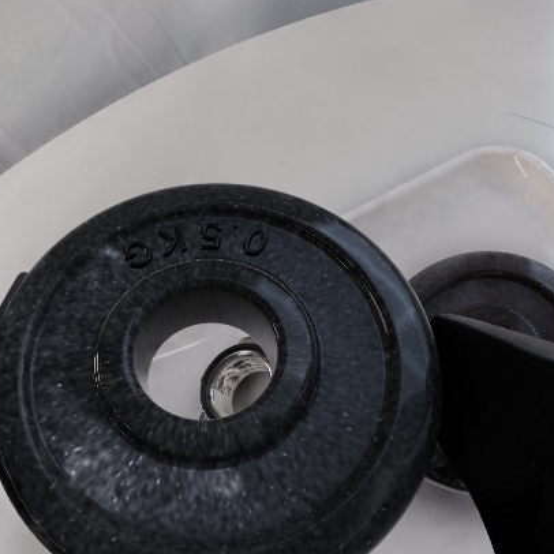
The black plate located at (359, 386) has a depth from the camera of 70 millimetres.
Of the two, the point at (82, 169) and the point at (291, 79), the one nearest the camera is the point at (291, 79).
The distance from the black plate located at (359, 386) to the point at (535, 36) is 330 millimetres.
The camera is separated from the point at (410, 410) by 65 millimetres.
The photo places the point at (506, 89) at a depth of 216 millimetres.
